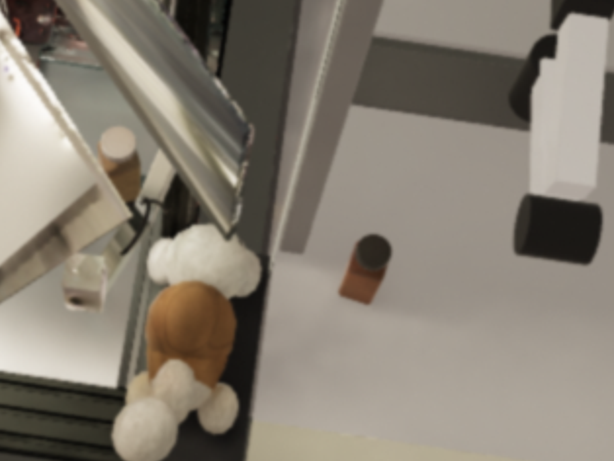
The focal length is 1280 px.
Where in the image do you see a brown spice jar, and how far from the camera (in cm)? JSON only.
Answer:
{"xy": [352, 286], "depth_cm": 150.5}

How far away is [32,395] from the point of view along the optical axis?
1.451 metres

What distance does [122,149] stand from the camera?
4.747ft

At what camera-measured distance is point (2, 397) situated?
1.445 meters

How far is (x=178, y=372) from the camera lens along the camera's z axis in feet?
4.463

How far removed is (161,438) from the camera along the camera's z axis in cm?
129.5

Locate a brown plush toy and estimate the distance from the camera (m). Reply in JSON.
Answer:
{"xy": [180, 362], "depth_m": 1.373}

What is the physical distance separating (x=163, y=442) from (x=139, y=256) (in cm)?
30.2

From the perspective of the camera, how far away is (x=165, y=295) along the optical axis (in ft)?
4.574

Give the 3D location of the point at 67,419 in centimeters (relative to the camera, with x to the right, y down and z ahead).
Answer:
(-27.7, 21.7, 145.4)

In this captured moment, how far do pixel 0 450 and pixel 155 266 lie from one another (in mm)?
277

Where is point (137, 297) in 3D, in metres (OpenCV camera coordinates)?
(-0.201, 0.080, 1.508)

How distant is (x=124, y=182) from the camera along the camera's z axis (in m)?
1.500

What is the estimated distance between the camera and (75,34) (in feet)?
5.397
